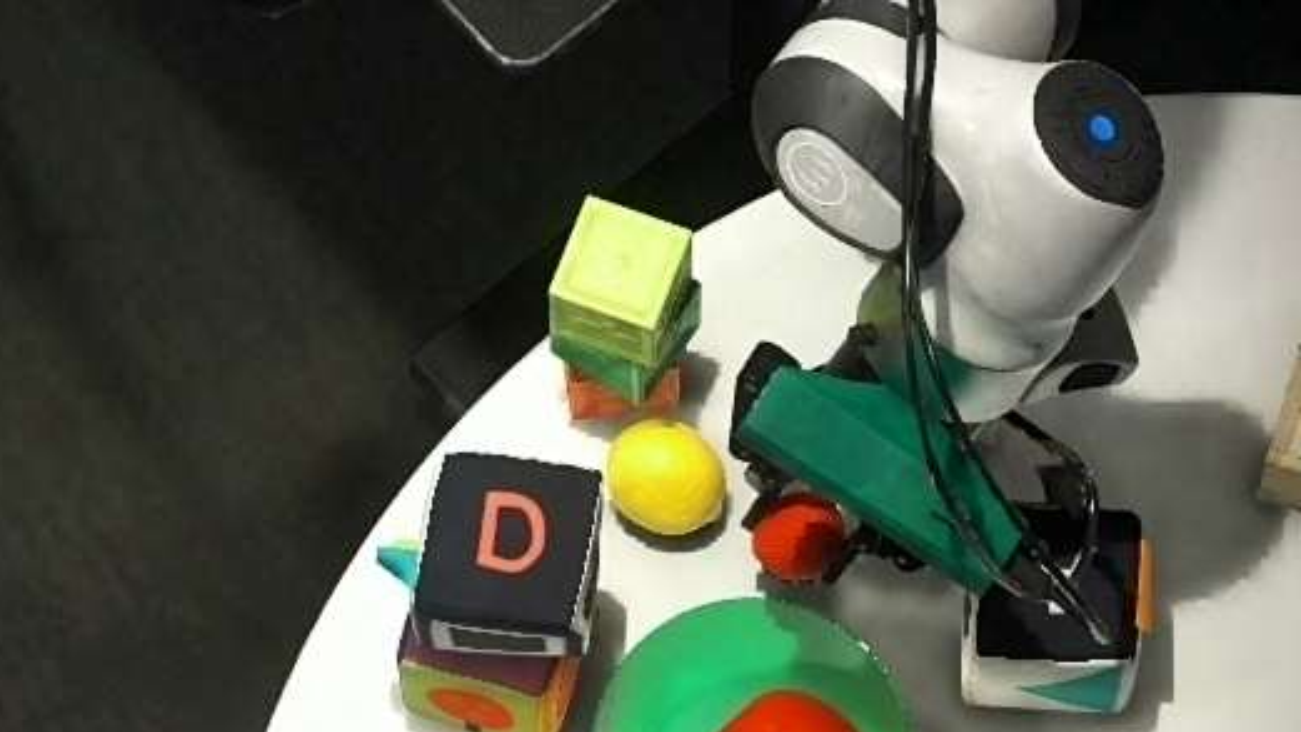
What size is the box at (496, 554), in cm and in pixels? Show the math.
Real size ≈ 9.8 cm
Endpoints: (389, 547), (598, 561)
Size in the image = √((598 - 389)² + (561 - 547)²) = 209 px
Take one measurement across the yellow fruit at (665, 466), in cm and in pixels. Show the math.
Real size ≈ 5.6 cm
Endpoints: (665, 419), (665, 534)
Size in the image = 534 - 419 = 115 px
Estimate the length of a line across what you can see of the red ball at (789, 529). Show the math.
Real size ≈ 3.9 cm
Endpoints: (767, 512), (831, 561)
Size in the image = √((831 - 767)² + (561 - 512)²) = 81 px
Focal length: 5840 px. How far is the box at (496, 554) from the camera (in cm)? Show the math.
Depth = focal length · real size / size in the image = 5840 · 9.8 / 209 = 273.8 cm
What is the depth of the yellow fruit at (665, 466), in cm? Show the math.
Depth = focal length · real size / size in the image = 5840 · 5.6 / 115 = 284.4 cm
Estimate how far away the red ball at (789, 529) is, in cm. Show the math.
Depth = focal length · real size / size in the image = 5840 · 3.9 / 81 = 281.2 cm
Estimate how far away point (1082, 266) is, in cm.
253.9
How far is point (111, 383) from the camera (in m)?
3.700
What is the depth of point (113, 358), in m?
3.706
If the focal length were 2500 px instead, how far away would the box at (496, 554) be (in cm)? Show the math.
Depth = focal length · real size / size in the image = 2500 · 9.8 / 209 = 117.2 cm
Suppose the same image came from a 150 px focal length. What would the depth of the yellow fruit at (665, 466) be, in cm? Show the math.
Depth = focal length · real size / size in the image = 150 · 5.6 / 115 = 7.3 cm
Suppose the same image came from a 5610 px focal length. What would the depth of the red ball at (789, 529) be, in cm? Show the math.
Depth = focal length · real size / size in the image = 5610 · 3.9 / 81 = 270.1 cm
